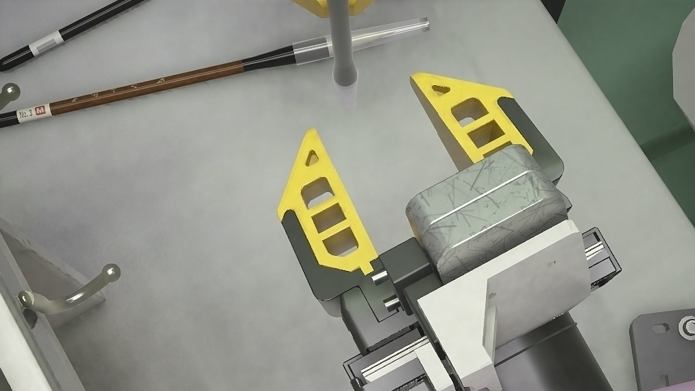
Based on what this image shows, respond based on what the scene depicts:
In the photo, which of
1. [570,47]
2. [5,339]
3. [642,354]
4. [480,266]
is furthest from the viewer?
[570,47]

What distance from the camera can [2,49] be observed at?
84.3 centimetres

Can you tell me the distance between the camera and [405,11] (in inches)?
33.22

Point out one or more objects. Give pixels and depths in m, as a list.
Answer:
- brown calligraphy brush (17, 118): 0.823 m
- black calligraphy brush (9, 62): 0.829 m

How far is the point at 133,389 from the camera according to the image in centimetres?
79.1

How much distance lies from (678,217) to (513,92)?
131 millimetres

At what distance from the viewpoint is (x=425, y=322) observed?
37.0cm

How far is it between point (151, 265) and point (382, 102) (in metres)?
0.181

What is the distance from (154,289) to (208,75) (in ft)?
0.463

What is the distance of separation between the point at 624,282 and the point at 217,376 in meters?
0.259

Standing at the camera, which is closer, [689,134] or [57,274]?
[57,274]

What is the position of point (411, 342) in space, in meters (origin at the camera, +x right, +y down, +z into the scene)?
(0.022, 0.049, 0.431)

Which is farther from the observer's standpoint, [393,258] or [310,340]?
[310,340]

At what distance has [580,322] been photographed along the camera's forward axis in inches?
31.31

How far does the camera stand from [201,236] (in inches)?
31.98

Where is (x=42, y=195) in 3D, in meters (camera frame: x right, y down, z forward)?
(-0.194, 0.000, 0.820)

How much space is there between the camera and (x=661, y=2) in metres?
1.626

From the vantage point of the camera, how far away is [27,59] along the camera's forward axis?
2.731ft
